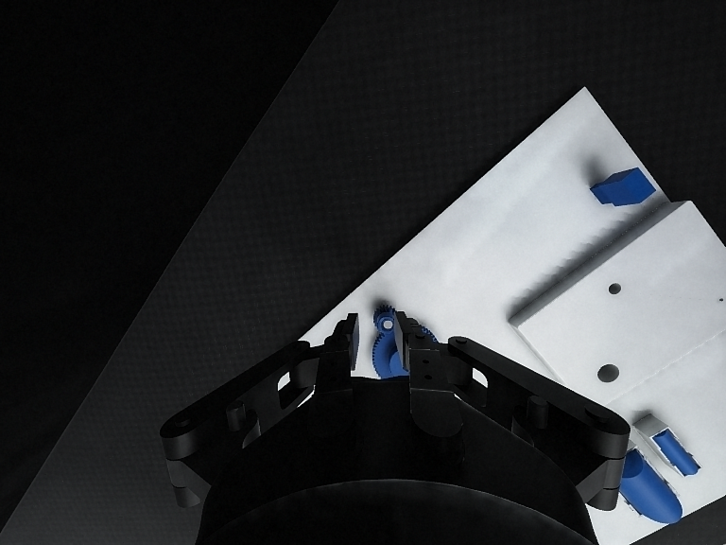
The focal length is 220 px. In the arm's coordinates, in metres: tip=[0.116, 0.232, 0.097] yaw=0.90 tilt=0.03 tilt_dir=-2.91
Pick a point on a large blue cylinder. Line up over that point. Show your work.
Large blue cylinder: at (660, 510)
Where the gripper would land: (376, 306)
Error right in the picture ≈ 0.224 m
Error up in the picture ≈ -0.168 m
Picture right, in the arm's axes = (cos(yaw), sin(yaw)) = (cos(0.90), sin(0.90)) = (0.622, 0.783)
Picture up, in the arm's axes = (-sin(yaw), cos(yaw)) = (-0.783, 0.622)
Move = error right × picture right + error up × picture up = 0.224 × (0.622, 0.783) + (-0.168) × (-0.783, 0.622) = (0.271, 0.071) m
New position = tip + move = (0.116, 0.232) + (0.271, 0.071) = (0.387, 0.303) m
Length of the move = √(0.271² + 0.071²) = 0.280 m
Lined up to begin with (within 0.02 m)? 0.280 ≥ 0.02, so no
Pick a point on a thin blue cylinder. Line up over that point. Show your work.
Thin blue cylinder: at (686, 466)
Where the gripper would land: (376, 306)
Error right in the picture ≈ 0.264 m
Error up in the picture ≈ -0.147 m
Picture right, in the arm's axes = (cos(yaw), sin(yaw)) = (cos(0.90), sin(0.90)) = (0.622, 0.783)
Picture up, in the arm's axes = (-sin(yaw), cos(yaw)) = (-0.783, 0.622)
Move = error right × picture right + error up × picture up = 0.264 × (0.622, 0.783) + (-0.147) × (-0.783, 0.622) = (0.279, 0.115) m
New position = tip + move = (0.116, 0.232) + (0.279, 0.115) = (0.395, 0.347) m
Length of the move = √(0.279² + 0.115²) = 0.302 m
Lined up to begin with (within 0.02 m)? 0.302 ≥ 0.02, so no
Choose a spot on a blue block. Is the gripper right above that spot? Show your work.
Blue block: at (635, 191)
Where the gripper would land: (376, 306)
Error right in the picture ≈ 0.180 m
Error up in the picture ≈ 0.085 m
Picture right, in the arm's axes = (cos(yaw), sin(yaw)) = (cos(0.90), sin(0.90)) = (0.622, 0.783)
Picture up, in the arm's axes = (-sin(yaw), cos(yaw)) = (-0.783, 0.622)
Move = error right × picture right + error up × picture up = 0.180 × (0.622, 0.783) + 0.085 × (-0.783, 0.622) = (0.045, 0.194) m
New position = tip + move = (0.116, 0.232) + (0.045, 0.194) = (0.161, 0.426) m
Length of the move = √(0.045² + 0.194²) = 0.199 m
Lined up (within 0.02 m)? 0.199 ≥ 0.02, so no
